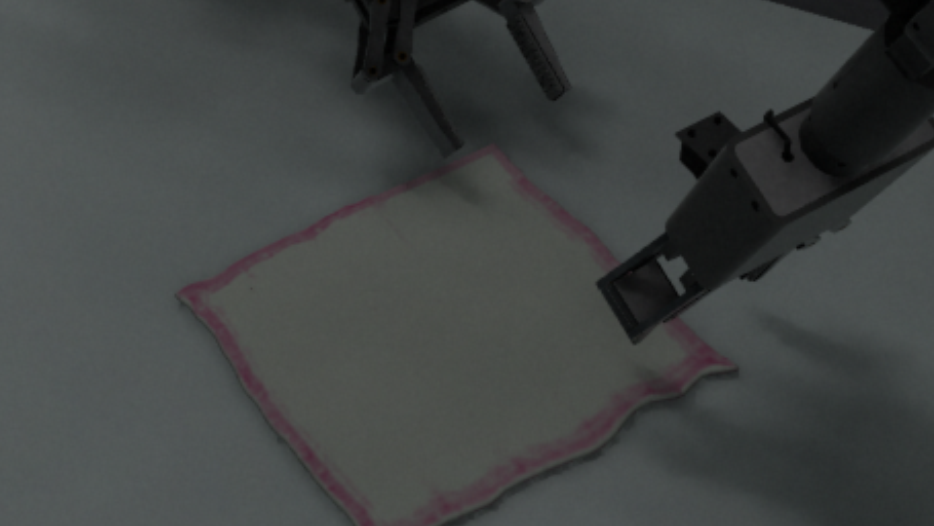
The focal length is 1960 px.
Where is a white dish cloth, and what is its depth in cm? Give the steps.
Location: (464, 381)
Edge pixels: (273, 429), (612, 254)
Span in pixels = √((612 - 273)² + (429 - 254)²) = 382 px
Physical span ≈ 22.0 cm
Depth = focal length · physical span / span in pixels = 1960 · 22.0 / 382 = 112.9 cm
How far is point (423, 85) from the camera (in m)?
1.136
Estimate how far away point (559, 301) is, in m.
1.083
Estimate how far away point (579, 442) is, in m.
1.004
